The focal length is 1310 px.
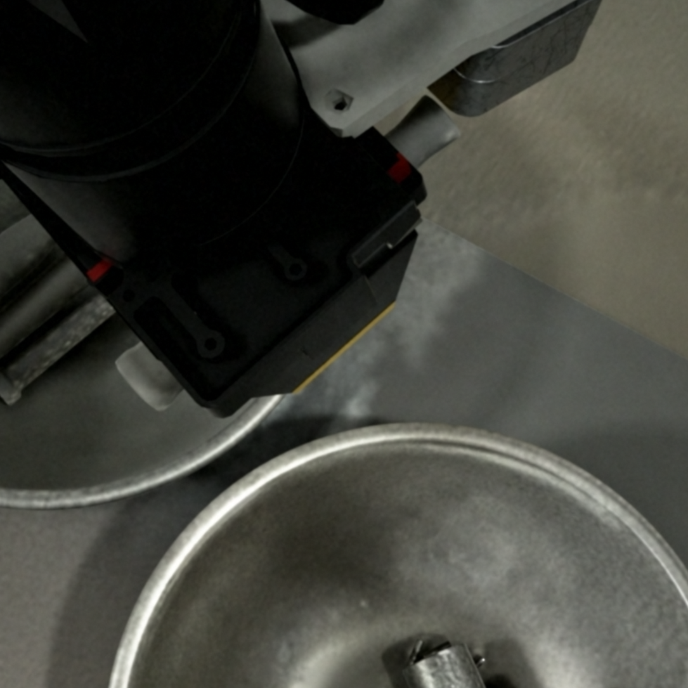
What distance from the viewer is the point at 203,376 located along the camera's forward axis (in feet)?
0.867

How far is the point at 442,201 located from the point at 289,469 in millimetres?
161

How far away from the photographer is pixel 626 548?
441 mm

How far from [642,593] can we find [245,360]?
0.233 metres

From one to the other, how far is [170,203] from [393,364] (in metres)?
0.291

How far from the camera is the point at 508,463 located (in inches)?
17.53

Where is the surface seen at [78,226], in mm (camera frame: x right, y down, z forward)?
(-52, -23, 255)

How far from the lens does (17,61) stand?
186 millimetres

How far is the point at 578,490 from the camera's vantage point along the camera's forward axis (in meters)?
0.439

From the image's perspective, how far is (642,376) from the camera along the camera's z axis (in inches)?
20.62

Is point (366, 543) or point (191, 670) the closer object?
point (191, 670)

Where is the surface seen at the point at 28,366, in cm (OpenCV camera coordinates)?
(-12.0, 0.8, 49.6)

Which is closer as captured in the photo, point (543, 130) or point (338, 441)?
point (338, 441)

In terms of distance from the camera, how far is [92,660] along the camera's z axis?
484 millimetres

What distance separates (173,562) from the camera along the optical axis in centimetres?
42.7

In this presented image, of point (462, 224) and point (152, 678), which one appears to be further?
point (462, 224)

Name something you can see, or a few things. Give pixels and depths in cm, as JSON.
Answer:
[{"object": "short metal cylinder", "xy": [449, 673], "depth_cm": 45.8}]

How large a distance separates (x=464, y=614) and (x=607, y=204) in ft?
0.603
